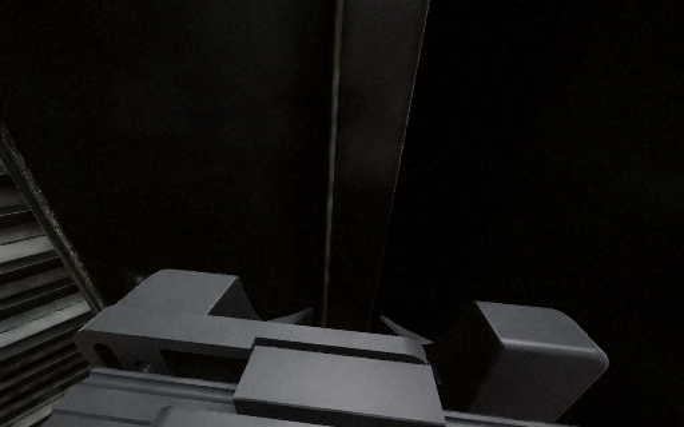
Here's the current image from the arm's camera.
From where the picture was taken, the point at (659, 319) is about 88mm away.
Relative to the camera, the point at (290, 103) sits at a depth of 104mm.
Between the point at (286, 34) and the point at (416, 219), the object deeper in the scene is the point at (416, 219).
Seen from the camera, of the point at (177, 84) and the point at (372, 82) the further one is the point at (177, 84).
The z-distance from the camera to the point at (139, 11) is 87mm.
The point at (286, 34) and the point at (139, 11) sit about 56mm from each other.
